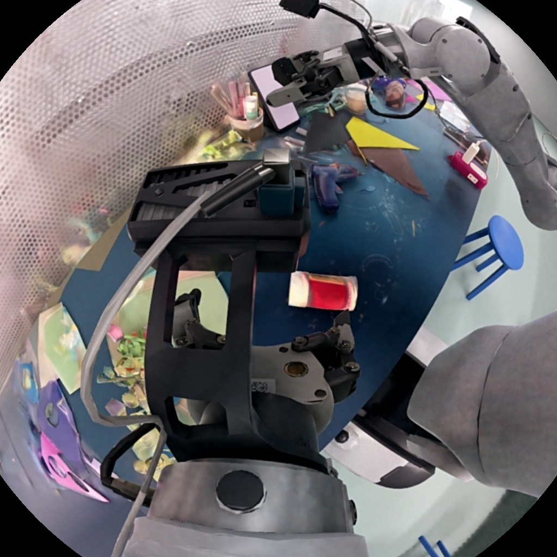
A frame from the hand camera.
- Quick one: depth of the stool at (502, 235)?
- about 77.7 centimeters
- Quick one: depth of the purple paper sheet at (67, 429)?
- about 25.8 centimeters
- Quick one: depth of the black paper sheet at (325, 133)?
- about 47.8 centimeters
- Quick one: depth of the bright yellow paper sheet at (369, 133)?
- about 48.4 centimeters
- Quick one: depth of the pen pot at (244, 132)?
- about 43.9 centimeters
